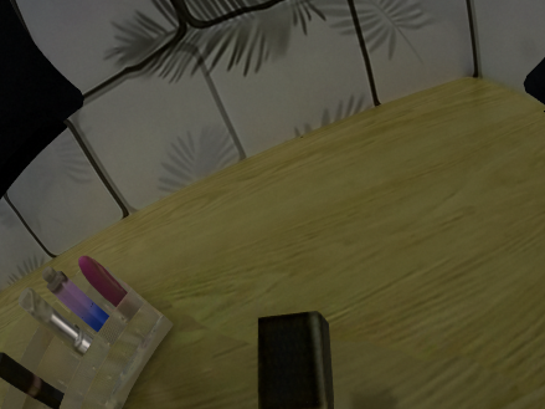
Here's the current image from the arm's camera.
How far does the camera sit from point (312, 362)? 8.1 cm
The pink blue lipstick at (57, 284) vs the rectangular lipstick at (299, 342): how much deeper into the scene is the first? 11.0 cm
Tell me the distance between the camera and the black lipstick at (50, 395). 16.6 cm
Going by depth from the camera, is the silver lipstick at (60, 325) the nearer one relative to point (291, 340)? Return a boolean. false
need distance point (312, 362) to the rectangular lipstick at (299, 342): 0.7 cm
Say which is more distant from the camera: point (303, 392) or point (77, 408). point (77, 408)
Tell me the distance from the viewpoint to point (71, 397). 17.6 cm
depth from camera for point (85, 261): 21.7 cm
